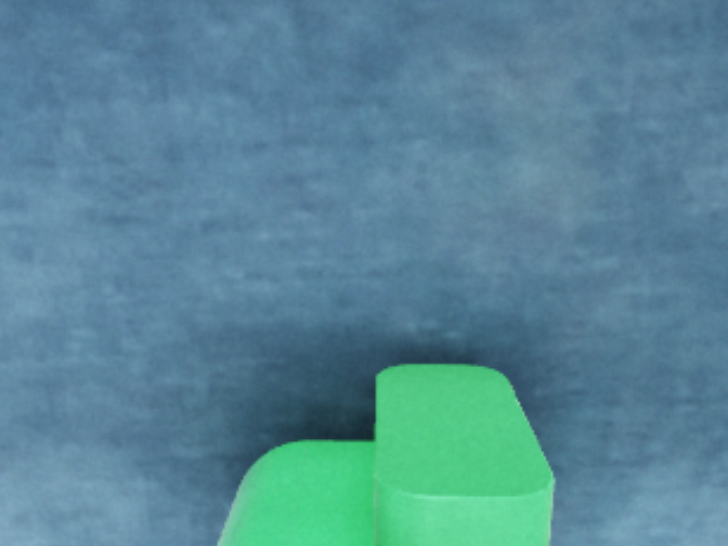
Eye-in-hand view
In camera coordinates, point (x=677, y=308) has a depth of 16.0 cm.
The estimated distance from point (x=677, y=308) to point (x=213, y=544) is 11.9 cm.
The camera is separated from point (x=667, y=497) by 16.9 cm.
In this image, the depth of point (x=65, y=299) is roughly 16.3 cm.
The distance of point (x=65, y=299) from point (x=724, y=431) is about 14.9 cm.
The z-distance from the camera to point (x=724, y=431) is 16.6 cm.
